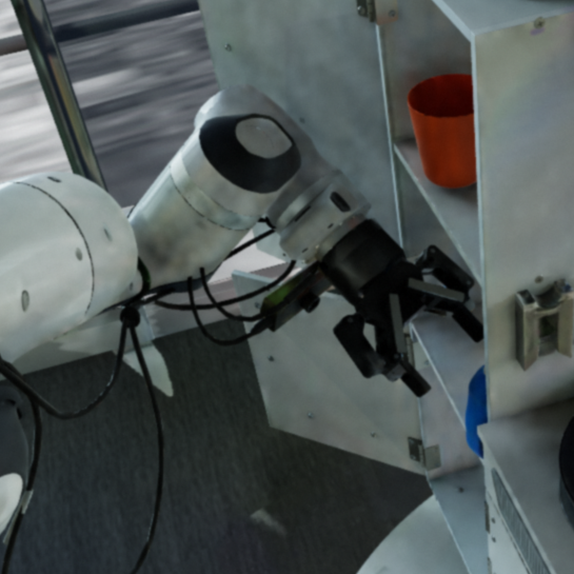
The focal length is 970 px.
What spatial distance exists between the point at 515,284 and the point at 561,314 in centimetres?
4.7

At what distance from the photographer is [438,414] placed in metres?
1.223

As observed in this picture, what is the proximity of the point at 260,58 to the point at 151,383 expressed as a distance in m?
0.420

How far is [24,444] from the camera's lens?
0.605 meters

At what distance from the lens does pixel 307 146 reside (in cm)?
93.7

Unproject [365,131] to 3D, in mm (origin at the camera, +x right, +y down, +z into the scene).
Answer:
(81, -159, 993)

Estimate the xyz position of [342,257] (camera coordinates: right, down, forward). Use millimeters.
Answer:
(53, -28, 917)

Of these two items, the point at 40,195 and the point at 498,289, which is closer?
the point at 40,195

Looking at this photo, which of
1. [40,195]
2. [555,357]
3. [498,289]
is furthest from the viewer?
[555,357]

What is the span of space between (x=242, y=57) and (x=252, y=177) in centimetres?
26.9

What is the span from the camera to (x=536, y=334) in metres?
0.790

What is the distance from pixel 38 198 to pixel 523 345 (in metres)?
0.402

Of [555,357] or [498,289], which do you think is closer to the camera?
[498,289]

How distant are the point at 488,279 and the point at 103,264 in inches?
11.83

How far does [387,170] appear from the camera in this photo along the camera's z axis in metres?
1.006

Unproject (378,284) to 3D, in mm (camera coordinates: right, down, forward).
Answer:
(88, -2, 930)

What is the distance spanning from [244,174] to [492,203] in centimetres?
22.6

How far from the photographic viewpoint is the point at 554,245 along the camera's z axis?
759mm

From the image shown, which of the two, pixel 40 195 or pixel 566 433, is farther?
pixel 566 433

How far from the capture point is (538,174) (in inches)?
28.06

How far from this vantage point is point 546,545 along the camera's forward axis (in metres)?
0.764

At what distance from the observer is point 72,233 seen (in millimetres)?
640

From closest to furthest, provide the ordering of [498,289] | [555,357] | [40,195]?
[40,195], [498,289], [555,357]
